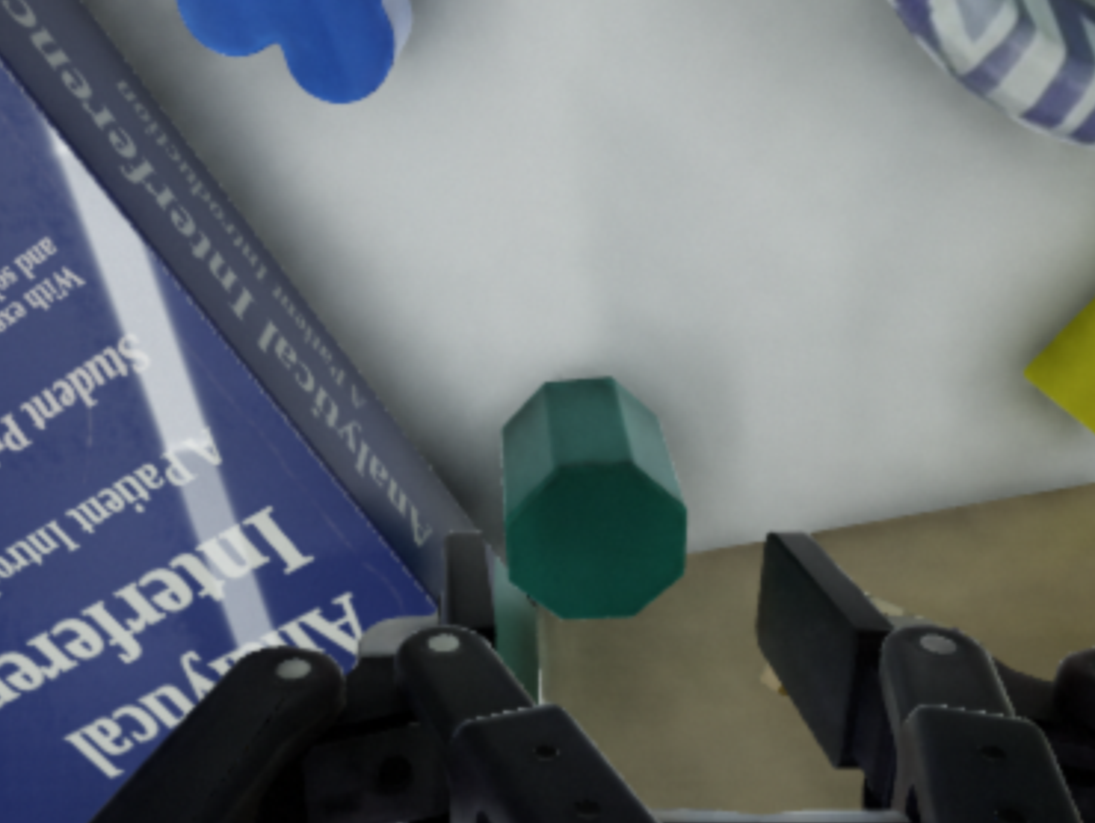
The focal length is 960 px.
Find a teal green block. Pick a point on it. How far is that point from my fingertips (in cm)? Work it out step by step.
Where the fingertips would meet: at (618, 574), depth ≈ 16.8 cm
Teal green block: at (602, 552), depth ≈ 19.8 cm
Ahead = object depth - fingertip depth = 19.8 - 16.8 = 3.0 cm
Right of the fingertips ≈ 0.3 cm
Down from the fingertips ≈ 0.0 cm
Distance = √(ahead² + right² + down²) = √(3.0² + 0.3² + 0.0²) = 3.0 cm
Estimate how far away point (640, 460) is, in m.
0.193
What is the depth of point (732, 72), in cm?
19.0
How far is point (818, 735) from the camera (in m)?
0.141
